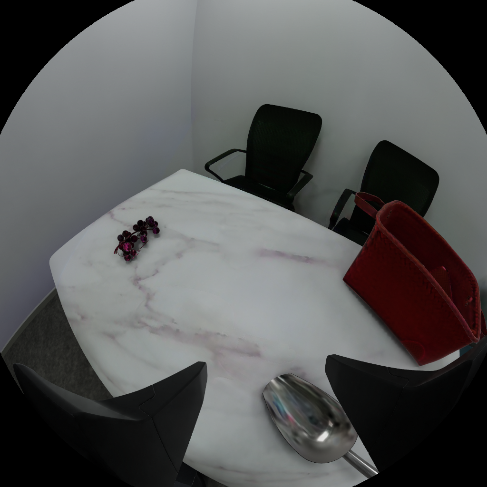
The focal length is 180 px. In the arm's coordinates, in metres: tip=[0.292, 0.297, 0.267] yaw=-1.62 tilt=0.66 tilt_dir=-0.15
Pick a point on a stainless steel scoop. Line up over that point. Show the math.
Stainless steel scoop: pixel (308, 421)
Going straight down, the gripper lands at: (239, 379)
Error right in the image ≈ 0.112 m
Error up in the image ≈ -0.088 m
Image right, in the arm's axes = (cos(yaw), sin(yaw)) = (cos(-1.62), sin(-1.62)) = (-0.049, -0.999)
Image up, in the arm's axes = (-sin(yaw), cos(yaw)) = (0.999, -0.049)
Move = error right × image right + error up × image up = 0.112 × (-0.049, -0.999) + (-0.088) × (0.999, -0.049) = (-0.093, -0.108) m
Goal = tip + move = (0.292, 0.297) + (-0.093, -0.108) = (0.199, 0.189) m
Distance to move = √((-0.093)² + (-0.108)²) = 0.143 m
Lined up to begin with (within 0.02 m)? 0.143 ≥ 0.02, so no
